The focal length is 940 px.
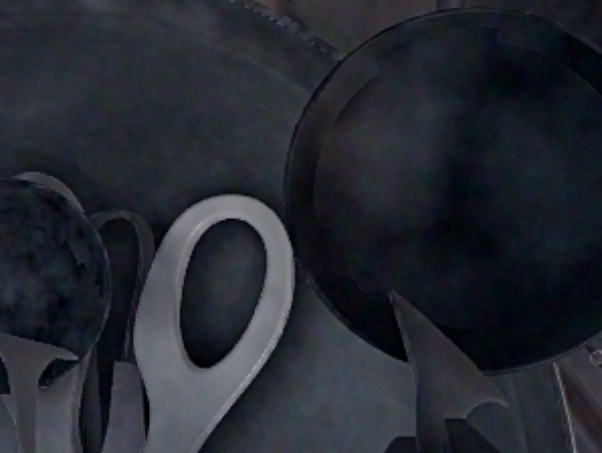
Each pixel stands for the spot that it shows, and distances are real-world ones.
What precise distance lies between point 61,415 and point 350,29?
152mm

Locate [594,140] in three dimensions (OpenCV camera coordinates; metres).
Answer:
(0.056, -0.016, 0.173)

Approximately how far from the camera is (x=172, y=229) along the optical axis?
0.971 ft

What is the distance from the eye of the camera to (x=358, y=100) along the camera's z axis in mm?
180

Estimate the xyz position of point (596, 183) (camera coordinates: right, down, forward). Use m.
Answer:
(0.056, -0.008, 0.172)

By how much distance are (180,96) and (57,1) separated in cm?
4.8

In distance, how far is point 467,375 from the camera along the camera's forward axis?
146 millimetres

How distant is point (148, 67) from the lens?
0.27m

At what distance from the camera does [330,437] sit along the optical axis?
0.30 m

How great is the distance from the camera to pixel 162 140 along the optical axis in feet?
1.00

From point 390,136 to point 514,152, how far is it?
0.03 meters

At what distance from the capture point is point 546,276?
0.17 metres

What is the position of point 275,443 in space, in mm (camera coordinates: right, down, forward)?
(-7, 68, 302)

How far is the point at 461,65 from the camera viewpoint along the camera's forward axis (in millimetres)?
181

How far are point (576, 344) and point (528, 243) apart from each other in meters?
0.03

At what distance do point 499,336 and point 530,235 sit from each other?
2.3cm

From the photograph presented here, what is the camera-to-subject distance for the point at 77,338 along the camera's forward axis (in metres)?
0.29
